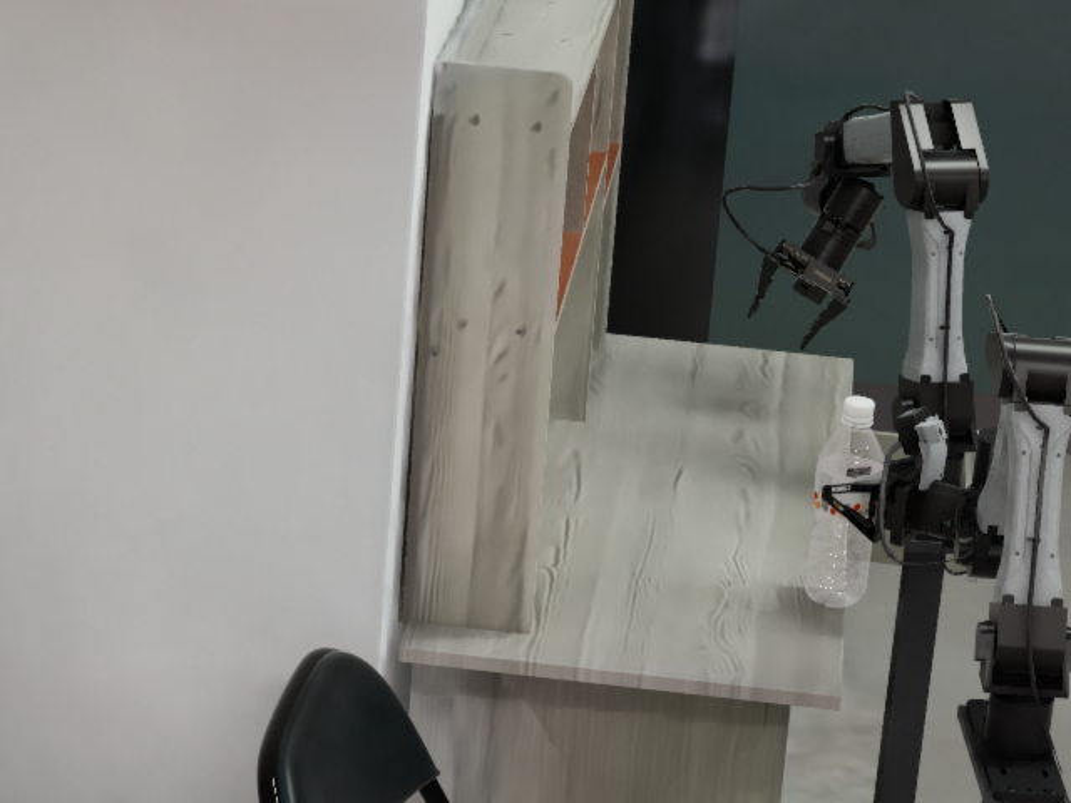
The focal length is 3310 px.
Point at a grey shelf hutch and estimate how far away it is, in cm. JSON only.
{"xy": [496, 131], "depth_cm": 324.7}
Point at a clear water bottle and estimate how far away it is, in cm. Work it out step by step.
Position in the image: (835, 534)
Opposite edges: (830, 607), (856, 423)
Size in the image = √((856 - 830)² + (607 - 423)²) = 186 px
Physical size ≈ 20.5 cm
Depth = focal length · physical size / size in the image = 3310 · 20.5 / 186 = 364.8 cm
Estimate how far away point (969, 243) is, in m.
5.901
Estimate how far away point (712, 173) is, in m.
5.908
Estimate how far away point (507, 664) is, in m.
3.383
